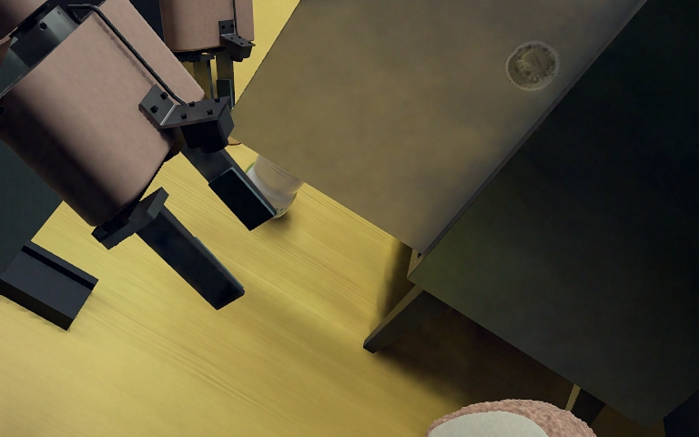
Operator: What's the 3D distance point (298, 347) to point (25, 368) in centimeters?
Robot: Between point (298, 347) and point (25, 368), the distance is 29.7 cm.
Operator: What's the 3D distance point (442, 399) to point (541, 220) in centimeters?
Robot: Between point (442, 399) and point (541, 220), the distance is 26.3 cm.
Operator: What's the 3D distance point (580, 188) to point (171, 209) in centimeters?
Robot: Between point (580, 188) and point (171, 209), the distance is 43.7 cm.
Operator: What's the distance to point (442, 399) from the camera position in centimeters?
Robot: In this image, the depth of point (442, 399) is roughly 106.9 cm.
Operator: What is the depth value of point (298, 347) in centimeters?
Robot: From the lens, point (298, 347) is about 99.9 cm away.
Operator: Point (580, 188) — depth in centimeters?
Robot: Seen from the camera, point (580, 188) lies at a depth of 89.2 cm.
